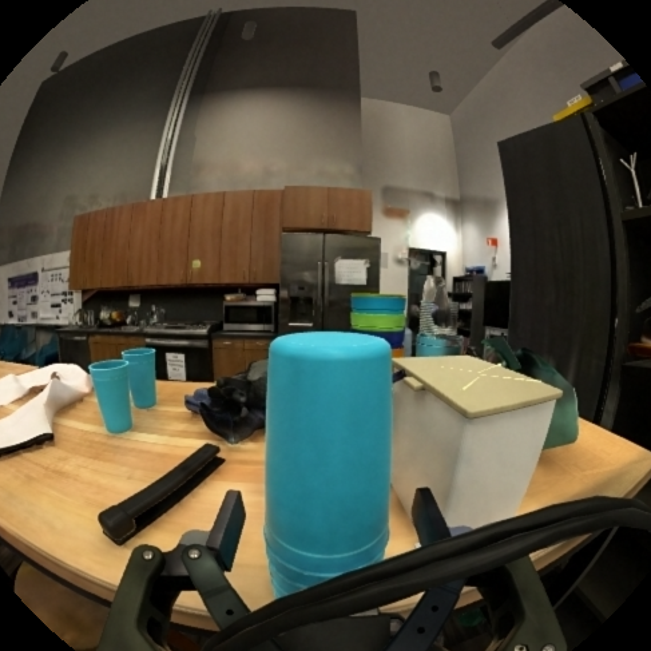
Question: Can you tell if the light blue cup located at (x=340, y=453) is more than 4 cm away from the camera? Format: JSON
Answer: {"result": true}

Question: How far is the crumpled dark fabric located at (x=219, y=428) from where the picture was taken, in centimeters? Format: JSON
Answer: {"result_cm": 37.1}

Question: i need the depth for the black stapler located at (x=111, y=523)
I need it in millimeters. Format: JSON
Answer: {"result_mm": 153}

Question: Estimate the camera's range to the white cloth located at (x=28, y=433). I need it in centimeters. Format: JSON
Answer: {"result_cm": 24.8}

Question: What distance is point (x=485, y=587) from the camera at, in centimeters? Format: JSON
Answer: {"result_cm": 6.4}

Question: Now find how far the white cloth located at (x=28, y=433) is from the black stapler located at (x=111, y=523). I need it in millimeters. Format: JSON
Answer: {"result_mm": 318}

